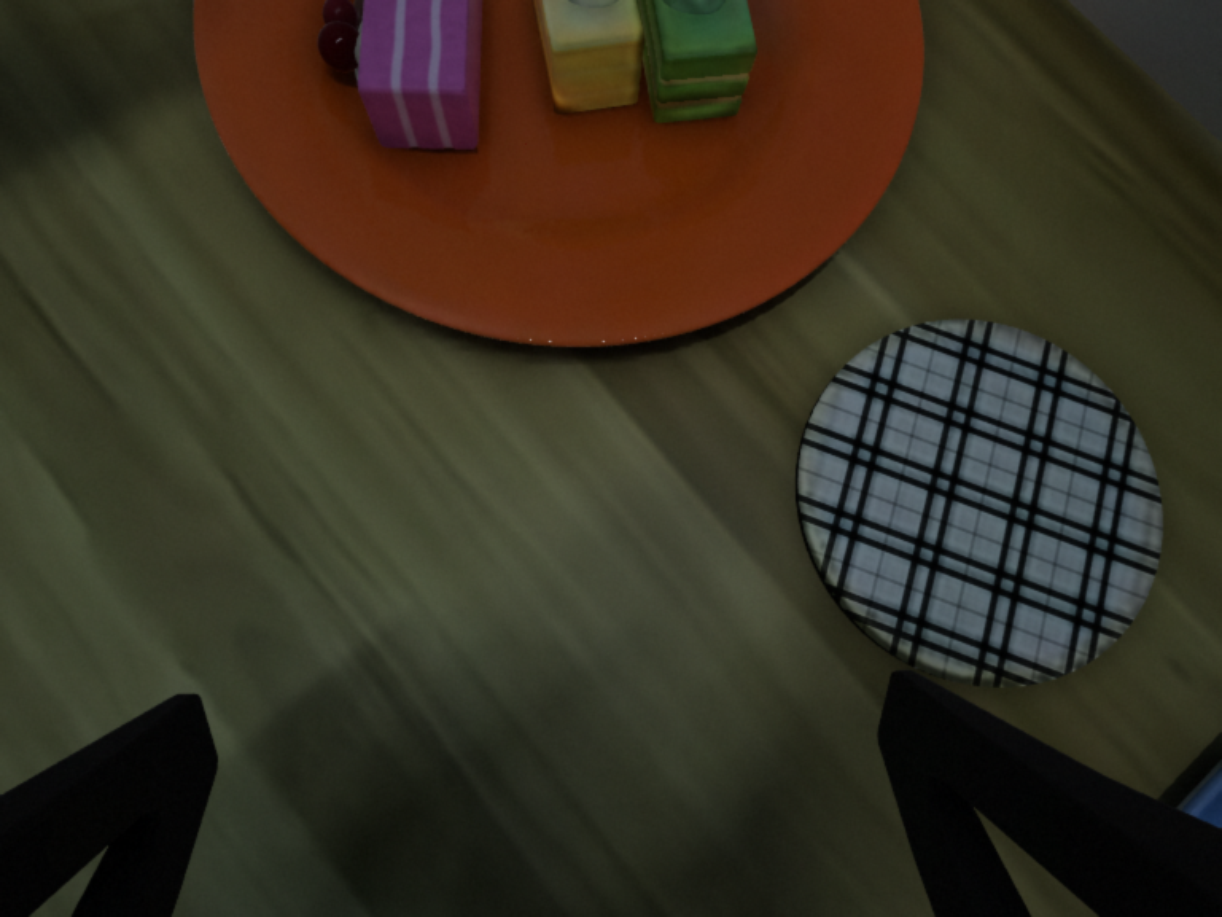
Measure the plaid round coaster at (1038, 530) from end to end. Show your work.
Physical size ≈ 10.9 cm
Opposite edges: (843, 368), (1116, 641)
Size in pixels = √((1116 - 843)² + (641 - 368)²) = 386 px
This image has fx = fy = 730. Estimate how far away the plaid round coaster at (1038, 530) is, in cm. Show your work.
Distance from the camera = focal length · physical size / size in pixels = 730 · 10.9 / 386 = 20.6 cm
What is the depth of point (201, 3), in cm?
21.9
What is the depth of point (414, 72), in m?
0.201
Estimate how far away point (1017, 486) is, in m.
0.214
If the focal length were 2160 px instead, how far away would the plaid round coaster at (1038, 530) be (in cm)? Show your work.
Distance from the camera = focal length · physical size / size in pixels = 2160 · 10.9 / 386 = 61.0 cm
